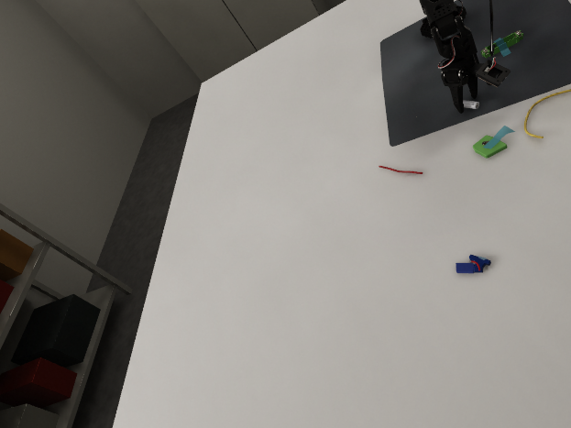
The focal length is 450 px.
[request] Depth reading at the green block @ 490,144?
[reply] 810 mm.
[request] What is the depth value of the blue connector clip @ 478,265?
[reply] 683 mm.
[request] Find the depth of pixel 294,187.
[reply] 1052 mm.
[request] What's the z-distance of pixel 96,409 from the camera?
[reply] 2014 mm.
[request] How far off is pixel 470,181 from whoever took this picture?
[reply] 796 mm.
[request] How much distance separates the camera from pixel 405,36?
[reply] 1186 mm.
